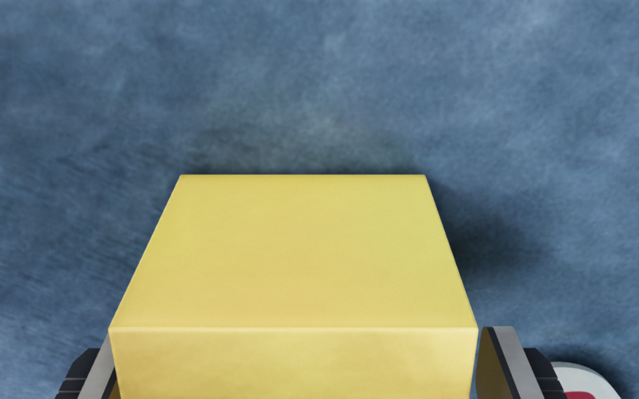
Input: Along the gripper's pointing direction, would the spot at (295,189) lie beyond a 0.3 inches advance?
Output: yep
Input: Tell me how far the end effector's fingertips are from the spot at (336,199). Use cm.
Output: Roughly 3.8 centimetres.
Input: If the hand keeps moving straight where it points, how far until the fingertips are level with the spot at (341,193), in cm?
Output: 1.8 centimetres ahead.
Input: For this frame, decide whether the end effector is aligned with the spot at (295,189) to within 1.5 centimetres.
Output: nope
